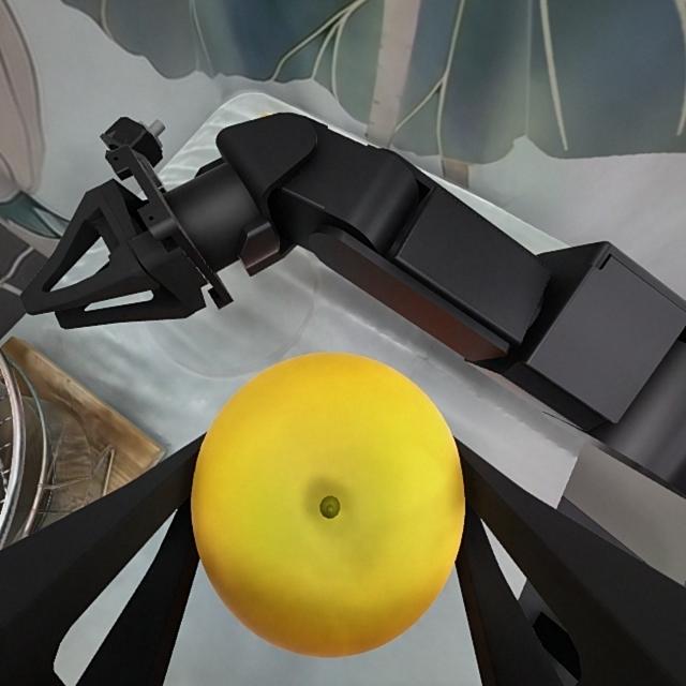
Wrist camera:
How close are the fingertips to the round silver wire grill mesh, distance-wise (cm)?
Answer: Straight-line range from the fingertips to the round silver wire grill mesh: 20.4 cm.
